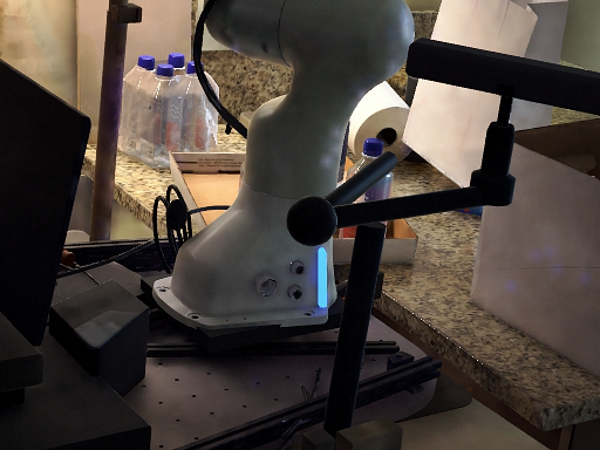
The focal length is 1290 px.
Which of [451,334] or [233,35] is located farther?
[451,334]

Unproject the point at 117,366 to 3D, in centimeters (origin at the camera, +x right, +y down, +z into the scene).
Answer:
(-18.8, 14.6, 133.2)

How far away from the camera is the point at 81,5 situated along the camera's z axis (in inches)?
90.46

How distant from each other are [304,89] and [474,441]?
422mm

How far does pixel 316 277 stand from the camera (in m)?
1.495

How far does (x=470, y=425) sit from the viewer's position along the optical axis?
1417mm

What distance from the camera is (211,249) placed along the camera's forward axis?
4.825 feet

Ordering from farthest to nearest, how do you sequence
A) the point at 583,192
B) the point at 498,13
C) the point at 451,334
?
the point at 498,13, the point at 451,334, the point at 583,192

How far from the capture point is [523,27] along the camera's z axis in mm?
2067

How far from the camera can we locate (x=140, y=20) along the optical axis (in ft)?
5.338

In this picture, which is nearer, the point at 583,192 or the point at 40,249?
the point at 40,249

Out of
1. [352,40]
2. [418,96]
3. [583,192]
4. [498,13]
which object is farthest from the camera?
[418,96]

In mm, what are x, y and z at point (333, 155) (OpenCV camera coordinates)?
(38, -79, 1467)

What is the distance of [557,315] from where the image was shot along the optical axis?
1724mm

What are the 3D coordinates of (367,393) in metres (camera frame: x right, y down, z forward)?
(0.073, 0.182, 1.392)

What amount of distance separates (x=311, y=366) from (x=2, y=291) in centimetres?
39.7

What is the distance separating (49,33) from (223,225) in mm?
949

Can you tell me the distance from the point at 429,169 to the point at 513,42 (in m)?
0.414

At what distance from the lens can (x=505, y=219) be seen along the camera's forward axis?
1783 millimetres

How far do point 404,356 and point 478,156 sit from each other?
774mm

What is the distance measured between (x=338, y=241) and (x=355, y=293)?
749 mm

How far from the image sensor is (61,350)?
1333mm

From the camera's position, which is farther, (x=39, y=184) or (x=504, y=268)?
(x=504, y=268)
